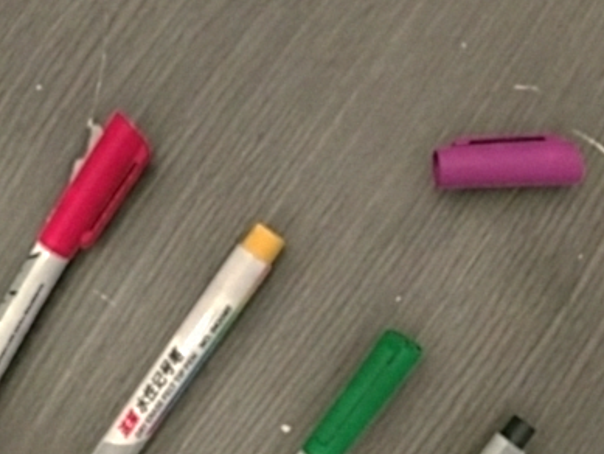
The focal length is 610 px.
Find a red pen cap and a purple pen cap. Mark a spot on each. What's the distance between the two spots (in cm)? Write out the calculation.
Red pen cap: pixel (65, 232), depth ~ 15.6 cm
Purple pen cap: pixel (486, 160), depth ~ 15.2 cm
Difference across the image ~ 11.3 cm
Depth difference = 15.6 - 15.2 = 0.4 cm
Distance = sqrt(difference across the image**2 + depth difference**2) = sqrt(11.3**2 + 0.4**2) = 11.3 cm
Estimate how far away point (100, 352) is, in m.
0.168
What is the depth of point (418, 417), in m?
0.166
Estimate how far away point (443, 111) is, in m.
0.163
